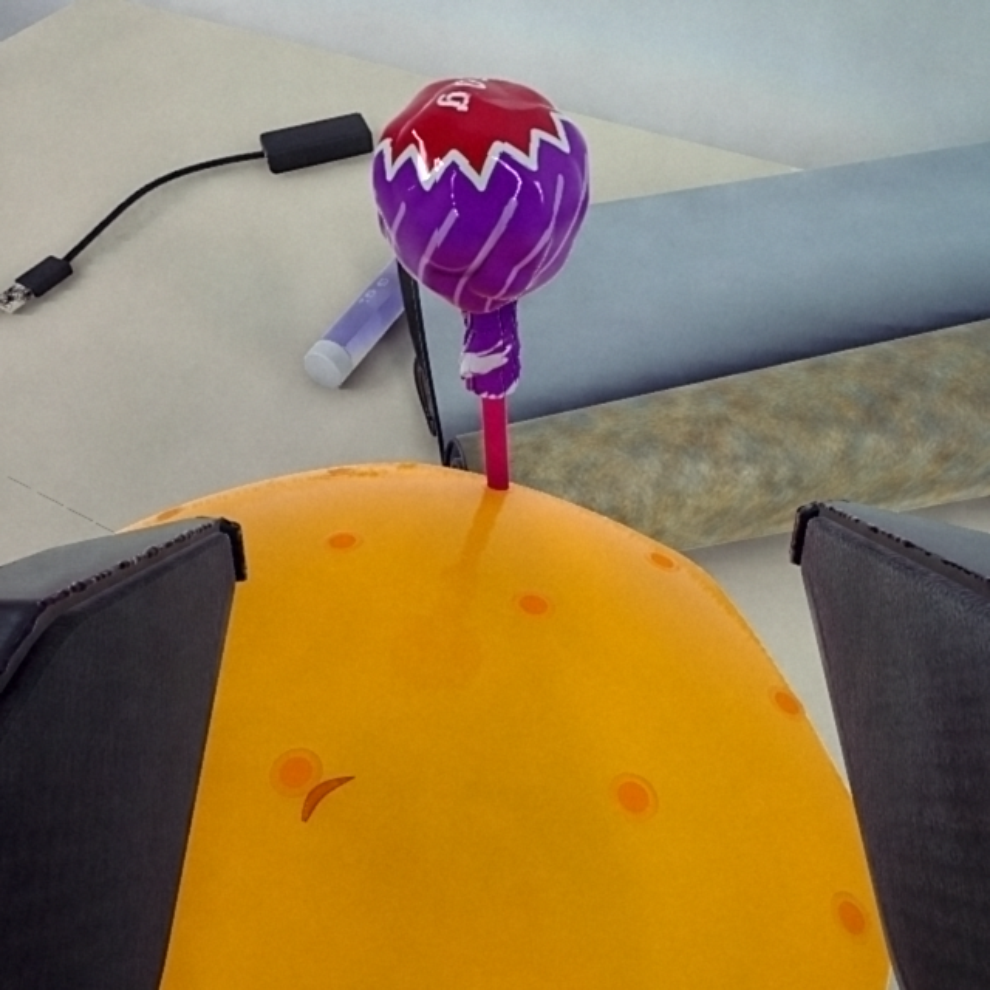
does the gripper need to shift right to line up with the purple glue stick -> no
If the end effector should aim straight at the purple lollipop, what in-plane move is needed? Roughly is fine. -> 0 centimetres right and 2 centimetres up
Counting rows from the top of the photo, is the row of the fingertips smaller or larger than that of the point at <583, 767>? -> smaller
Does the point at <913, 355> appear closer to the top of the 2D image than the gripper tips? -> yes
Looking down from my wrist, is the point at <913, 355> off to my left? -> no
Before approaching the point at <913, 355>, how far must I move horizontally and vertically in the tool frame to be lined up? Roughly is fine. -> 16 centimetres right and 11 centimetres down
